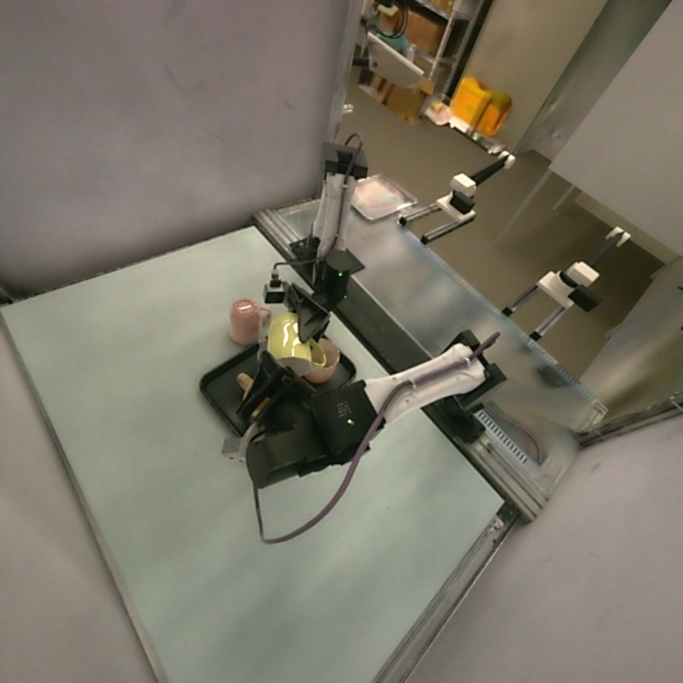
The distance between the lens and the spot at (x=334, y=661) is 572 mm.
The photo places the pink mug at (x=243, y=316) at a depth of 789 mm.
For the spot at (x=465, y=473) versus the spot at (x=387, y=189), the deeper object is the spot at (x=387, y=189).
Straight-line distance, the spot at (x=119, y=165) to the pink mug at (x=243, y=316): 466 mm.
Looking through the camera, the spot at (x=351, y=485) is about 737 mm away.
